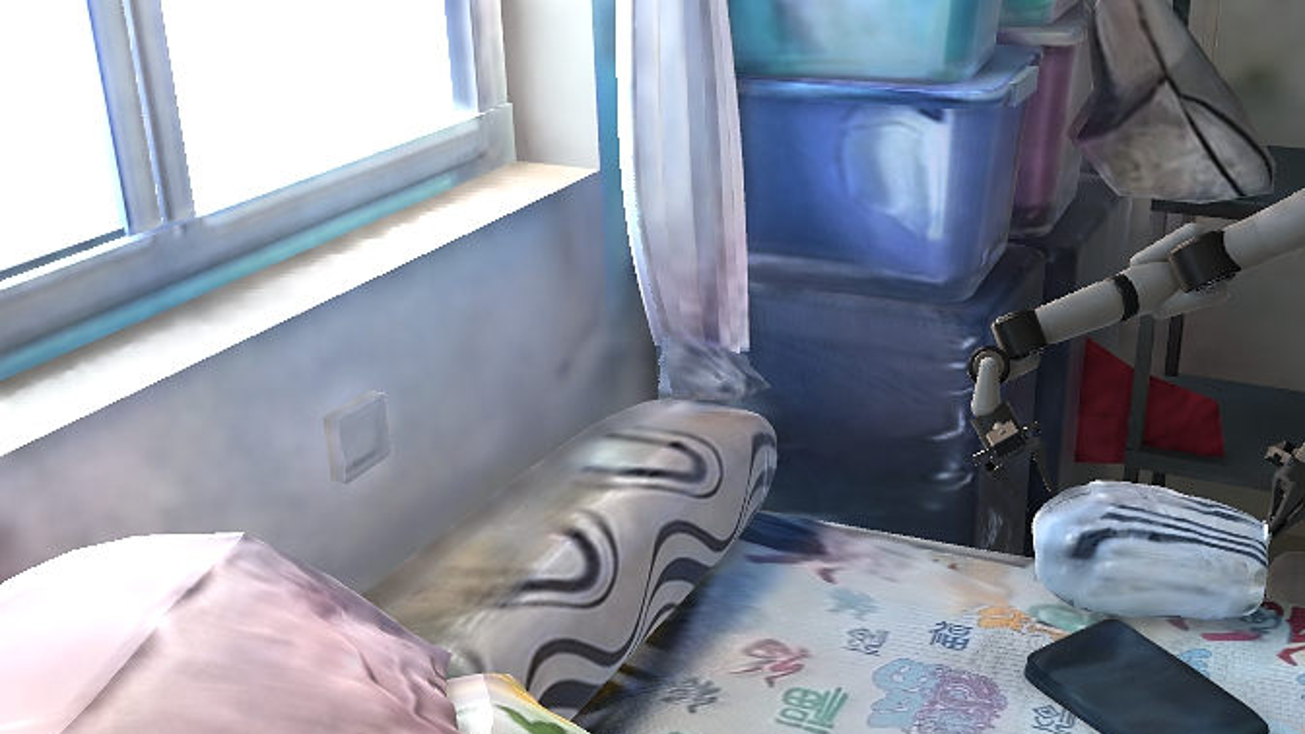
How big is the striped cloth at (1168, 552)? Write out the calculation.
Actual size ≈ 29.8 cm
Endpoints: (1033, 540), (1267, 562)
Size in pixels = sqrt((1267 - 1033)^2 + (562 - 540)^2) = 235 px
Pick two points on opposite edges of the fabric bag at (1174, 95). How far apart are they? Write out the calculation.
Actual size ≈ 28.6 cm
Endpoints: (1166, 199), (1181, 19)
Size in pixels = sqrt((1181 - 1166)^2 + (199 - 19)^2) = 181 px
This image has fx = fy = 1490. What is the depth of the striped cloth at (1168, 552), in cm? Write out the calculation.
Distance = focal length * actual size / size in pixels = 1490 * 29.8 / 235 = 188.9 cm
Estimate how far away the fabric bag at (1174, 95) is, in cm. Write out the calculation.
Distance = focal length * actual size / size in pixels = 1490 * 28.6 / 181 = 235.4 cm
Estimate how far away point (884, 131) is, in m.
2.157
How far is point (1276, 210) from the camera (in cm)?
202.8
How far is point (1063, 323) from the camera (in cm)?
203.3
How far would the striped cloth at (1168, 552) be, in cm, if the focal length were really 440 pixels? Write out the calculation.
Distance = focal length * actual size / size in pixels = 440 * 29.8 / 235 = 55.8 cm
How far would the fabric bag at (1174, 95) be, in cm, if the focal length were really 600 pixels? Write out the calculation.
Distance = focal length * actual size / size in pixels = 600 * 28.6 / 181 = 94.8 cm
